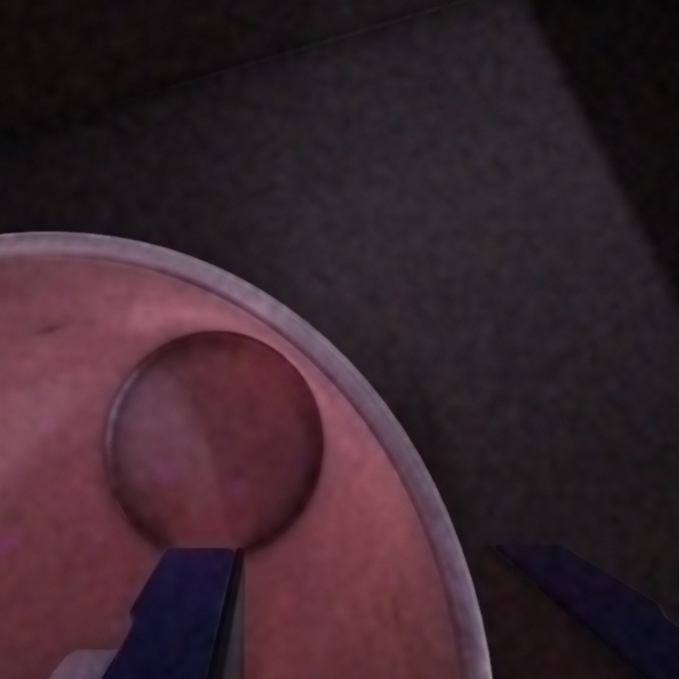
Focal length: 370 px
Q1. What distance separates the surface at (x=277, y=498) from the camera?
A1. 12.8 cm.

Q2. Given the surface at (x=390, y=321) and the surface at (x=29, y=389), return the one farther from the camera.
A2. The surface at (x=390, y=321).

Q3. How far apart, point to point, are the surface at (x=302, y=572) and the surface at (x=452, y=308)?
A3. 9.6 cm.

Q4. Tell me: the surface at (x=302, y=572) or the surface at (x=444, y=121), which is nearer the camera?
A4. The surface at (x=302, y=572).

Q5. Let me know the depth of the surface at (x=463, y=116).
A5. 14.9 cm.

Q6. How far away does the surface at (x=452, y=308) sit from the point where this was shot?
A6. 14.5 cm.

